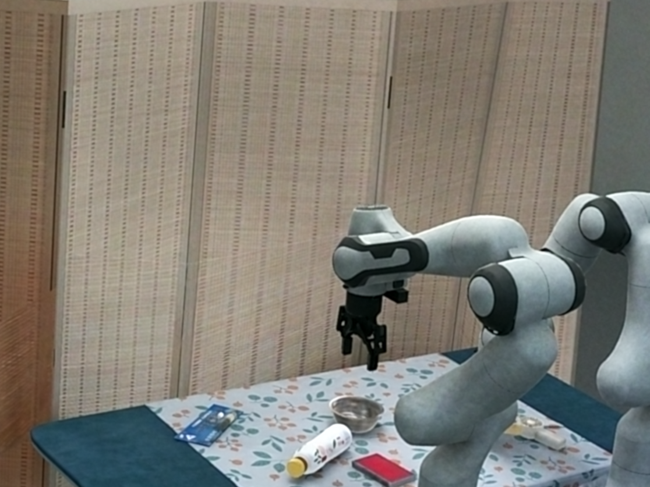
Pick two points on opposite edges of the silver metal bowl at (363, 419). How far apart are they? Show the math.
Real size ≈ 11.5 cm
Edges: (333, 414), (381, 414)
Size in the image = 381 − 333 = 48 px
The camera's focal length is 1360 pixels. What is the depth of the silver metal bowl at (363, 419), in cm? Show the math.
Distance from the camera = focal length × real size / size in the image = 1360 × 11.5 / 48 = 325.8 cm
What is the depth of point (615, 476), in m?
2.81
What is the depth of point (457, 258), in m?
2.41
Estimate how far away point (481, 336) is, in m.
3.01
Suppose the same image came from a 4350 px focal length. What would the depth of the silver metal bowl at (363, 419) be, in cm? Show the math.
Distance from the camera = focal length × real size / size in the image = 4350 × 11.5 / 48 = 1042.2 cm
